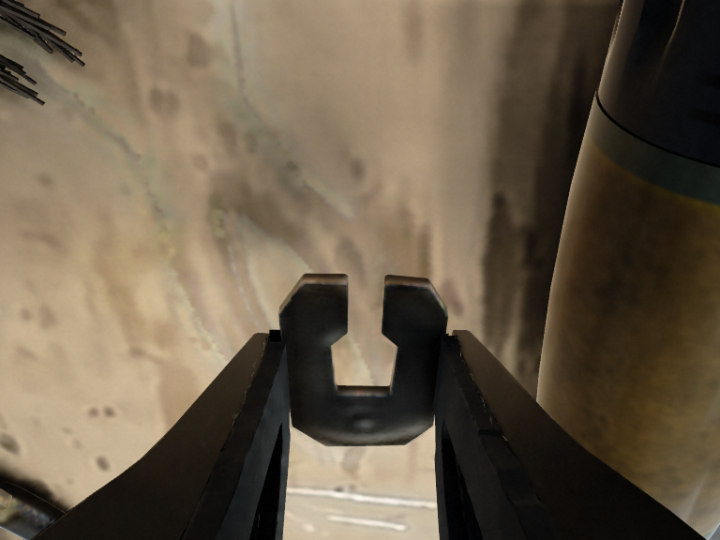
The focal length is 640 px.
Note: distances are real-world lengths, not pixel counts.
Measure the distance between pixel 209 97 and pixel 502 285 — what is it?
0.245ft

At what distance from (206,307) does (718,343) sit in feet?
0.338

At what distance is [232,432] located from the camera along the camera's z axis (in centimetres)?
6.7

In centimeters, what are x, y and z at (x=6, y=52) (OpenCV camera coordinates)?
(-6.2, -3.8, 11.2)

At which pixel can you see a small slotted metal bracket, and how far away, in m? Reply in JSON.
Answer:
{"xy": [410, 321], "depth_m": 0.091}

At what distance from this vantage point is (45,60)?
4.45 inches

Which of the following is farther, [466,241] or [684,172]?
[466,241]

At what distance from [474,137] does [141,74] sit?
6.2 centimetres

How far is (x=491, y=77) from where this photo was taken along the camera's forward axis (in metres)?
0.116

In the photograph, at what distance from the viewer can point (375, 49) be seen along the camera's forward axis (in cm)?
11.3

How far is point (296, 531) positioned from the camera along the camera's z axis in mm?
206

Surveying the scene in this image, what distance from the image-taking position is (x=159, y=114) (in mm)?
119

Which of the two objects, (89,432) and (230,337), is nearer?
(230,337)

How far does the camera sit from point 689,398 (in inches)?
4.00

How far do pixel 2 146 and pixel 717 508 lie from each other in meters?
0.153

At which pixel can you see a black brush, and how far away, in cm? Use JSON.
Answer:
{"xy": [28, 20], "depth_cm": 9.1}

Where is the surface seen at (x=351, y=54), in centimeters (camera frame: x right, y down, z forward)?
(-0.2, -3.8, 11.3)

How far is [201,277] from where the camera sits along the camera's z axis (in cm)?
14.3

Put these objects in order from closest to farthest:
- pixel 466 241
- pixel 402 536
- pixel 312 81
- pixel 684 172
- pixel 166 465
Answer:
1. pixel 166 465
2. pixel 684 172
3. pixel 312 81
4. pixel 466 241
5. pixel 402 536
